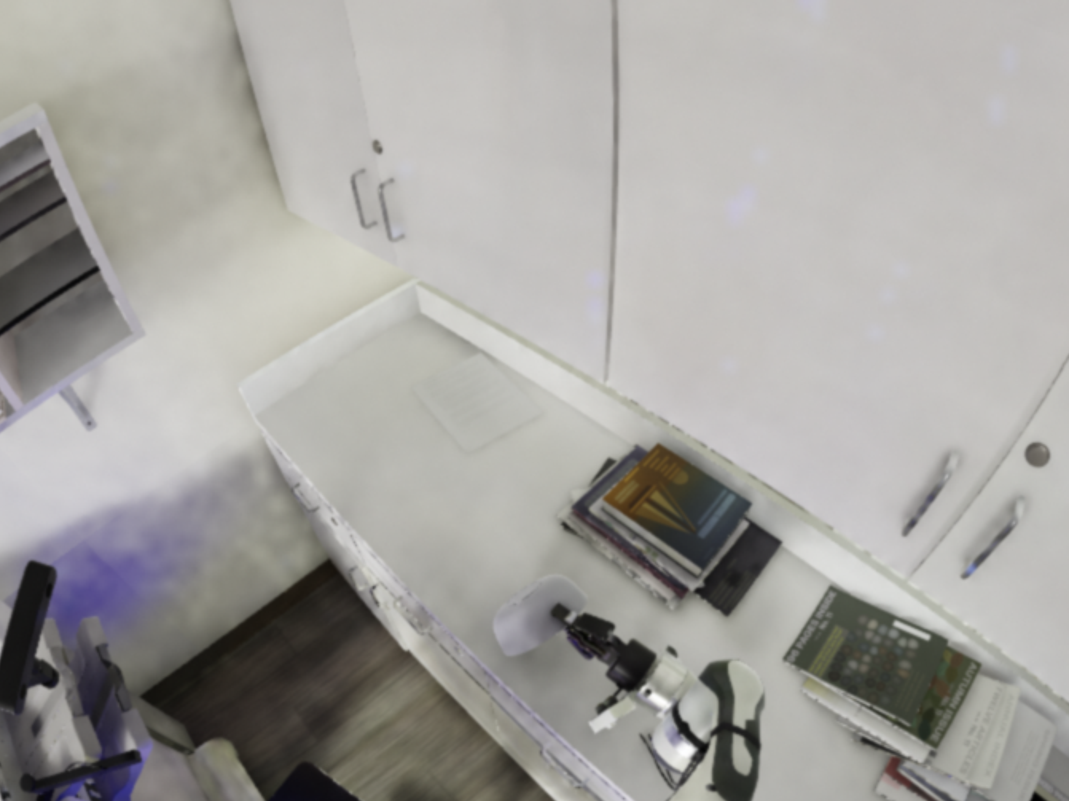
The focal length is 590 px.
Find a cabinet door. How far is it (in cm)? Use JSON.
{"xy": [515, 105], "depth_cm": 57.9}
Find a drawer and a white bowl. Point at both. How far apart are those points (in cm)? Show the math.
Drawer: at (470, 669), depth ≈ 112.8 cm
White bowl: at (524, 634), depth ≈ 87.8 cm
Offset in the image plane ≈ 19.0 cm
Depth offset = 112.8 − 87.8 = 25.0 cm
Distance = √(offset in the image plane² + depth offset²) = √(19.0² + 25.0²) = 31.4 cm
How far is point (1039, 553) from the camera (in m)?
0.344
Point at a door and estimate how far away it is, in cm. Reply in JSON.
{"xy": [308, 155], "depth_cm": 102.4}
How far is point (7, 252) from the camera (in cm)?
87.3
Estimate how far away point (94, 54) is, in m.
0.804
